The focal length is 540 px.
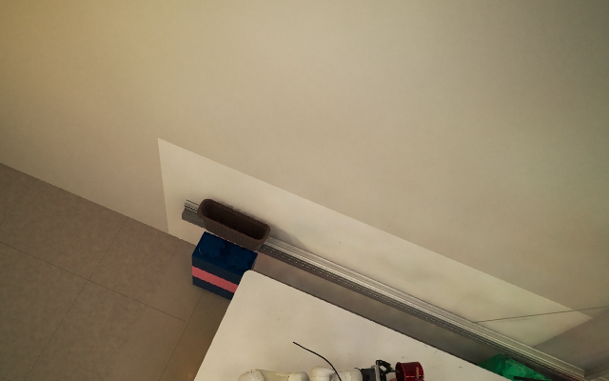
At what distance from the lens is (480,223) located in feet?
6.635

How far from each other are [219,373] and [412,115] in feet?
4.604

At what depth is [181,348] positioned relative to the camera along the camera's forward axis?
2.887 metres

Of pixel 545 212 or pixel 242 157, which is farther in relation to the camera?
pixel 242 157

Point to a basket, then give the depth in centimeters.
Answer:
(247, 233), 273.6 centimeters

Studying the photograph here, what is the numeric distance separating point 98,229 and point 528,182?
237.5 centimetres

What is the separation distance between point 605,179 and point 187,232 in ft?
7.067

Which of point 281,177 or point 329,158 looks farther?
point 281,177

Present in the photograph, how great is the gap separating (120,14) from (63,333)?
70.65 inches

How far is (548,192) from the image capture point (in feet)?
5.767

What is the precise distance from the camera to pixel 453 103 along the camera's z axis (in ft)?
5.235

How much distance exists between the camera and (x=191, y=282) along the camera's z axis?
3073mm

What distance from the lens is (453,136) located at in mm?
1707

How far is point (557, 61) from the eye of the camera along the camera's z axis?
53.62 inches

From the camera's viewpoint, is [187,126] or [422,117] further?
[187,126]

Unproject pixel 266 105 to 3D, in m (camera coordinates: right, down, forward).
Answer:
(-0.132, -0.299, 1.911)

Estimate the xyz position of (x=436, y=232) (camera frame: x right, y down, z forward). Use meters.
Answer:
(0.528, 0.170, 2.178)

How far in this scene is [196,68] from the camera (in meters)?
1.885
